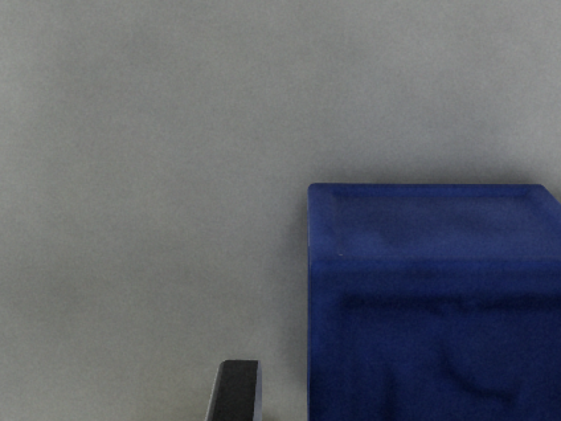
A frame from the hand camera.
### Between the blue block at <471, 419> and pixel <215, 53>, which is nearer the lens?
The blue block at <471, 419>.

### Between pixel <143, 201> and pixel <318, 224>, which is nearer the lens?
Pixel <318, 224>.

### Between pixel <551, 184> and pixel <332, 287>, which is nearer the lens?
Pixel <332, 287>.

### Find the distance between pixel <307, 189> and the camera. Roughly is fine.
0.20 meters.

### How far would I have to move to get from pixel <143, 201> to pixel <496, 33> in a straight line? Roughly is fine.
0.09 meters.

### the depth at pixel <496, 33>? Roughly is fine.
0.20 meters.

